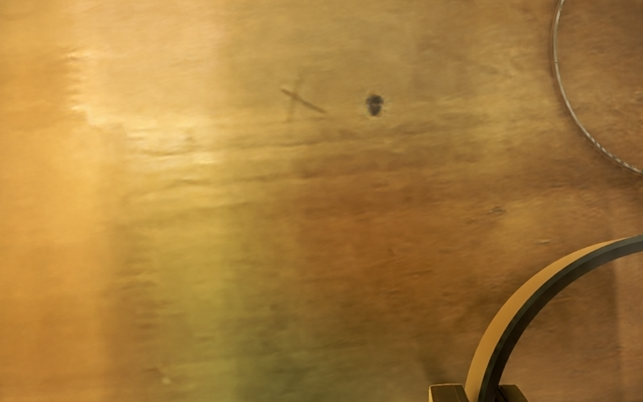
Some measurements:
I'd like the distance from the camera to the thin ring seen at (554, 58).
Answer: Around 223 millimetres
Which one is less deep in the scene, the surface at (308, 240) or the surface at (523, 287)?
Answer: The surface at (523, 287)
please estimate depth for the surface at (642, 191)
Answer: Around 225 millimetres
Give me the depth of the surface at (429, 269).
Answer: Around 223 millimetres
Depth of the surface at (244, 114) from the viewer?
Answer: Around 226 millimetres
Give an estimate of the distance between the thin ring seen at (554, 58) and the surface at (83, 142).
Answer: Around 140 millimetres
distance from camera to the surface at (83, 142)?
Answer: Around 225 millimetres
